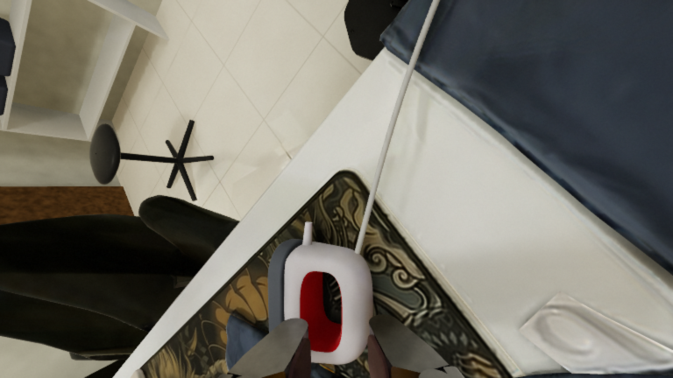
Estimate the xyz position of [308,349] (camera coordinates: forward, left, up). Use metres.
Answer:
(0.142, 0.018, -0.101)

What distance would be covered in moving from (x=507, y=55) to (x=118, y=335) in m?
0.859

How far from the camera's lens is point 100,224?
0.366m

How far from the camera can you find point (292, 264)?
0.635ft

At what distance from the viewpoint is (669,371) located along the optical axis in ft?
0.431

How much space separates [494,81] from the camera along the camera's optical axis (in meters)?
0.164

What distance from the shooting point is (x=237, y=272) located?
307 mm

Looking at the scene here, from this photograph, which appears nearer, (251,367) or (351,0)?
(251,367)

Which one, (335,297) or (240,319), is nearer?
(335,297)

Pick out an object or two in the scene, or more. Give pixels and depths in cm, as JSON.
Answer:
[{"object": "clear plastic packaging", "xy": [577, 350], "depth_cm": 15.0}]

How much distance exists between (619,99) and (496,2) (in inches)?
4.05

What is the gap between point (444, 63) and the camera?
179 mm

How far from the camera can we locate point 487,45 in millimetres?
167

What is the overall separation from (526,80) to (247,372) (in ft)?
0.814

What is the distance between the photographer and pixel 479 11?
0.169 metres

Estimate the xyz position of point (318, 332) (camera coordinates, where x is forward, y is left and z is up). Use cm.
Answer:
(20.9, 1.7, -13.3)

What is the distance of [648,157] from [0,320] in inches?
28.24

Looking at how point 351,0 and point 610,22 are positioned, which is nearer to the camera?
point 610,22
